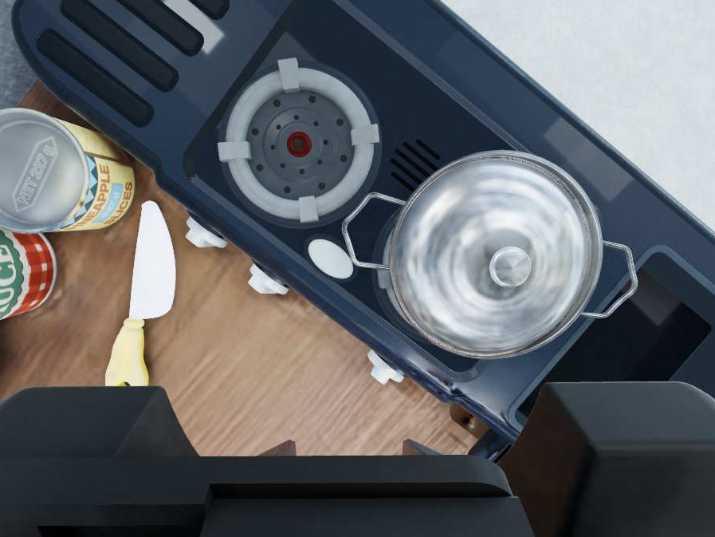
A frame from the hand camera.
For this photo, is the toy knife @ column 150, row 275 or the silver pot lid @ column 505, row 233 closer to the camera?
The silver pot lid
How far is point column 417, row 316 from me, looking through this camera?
19.4 centimeters
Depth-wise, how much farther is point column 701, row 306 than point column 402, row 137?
4.0 centimeters
